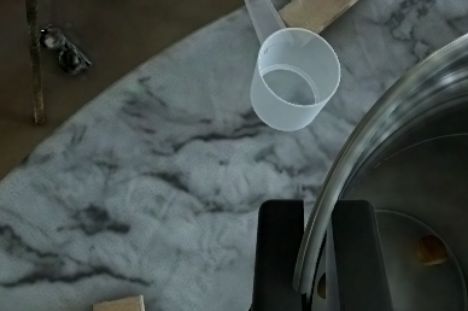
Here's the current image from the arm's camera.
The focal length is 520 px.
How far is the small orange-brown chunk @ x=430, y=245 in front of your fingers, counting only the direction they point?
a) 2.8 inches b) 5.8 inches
a) 2.8 inches

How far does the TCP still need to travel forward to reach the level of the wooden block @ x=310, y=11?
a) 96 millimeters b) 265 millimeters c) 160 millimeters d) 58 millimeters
b) 265 millimeters

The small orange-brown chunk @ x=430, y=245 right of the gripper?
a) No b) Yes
b) Yes

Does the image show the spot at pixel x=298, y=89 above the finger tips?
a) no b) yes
b) yes

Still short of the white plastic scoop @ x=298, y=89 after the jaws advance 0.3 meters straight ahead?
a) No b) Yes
a) No

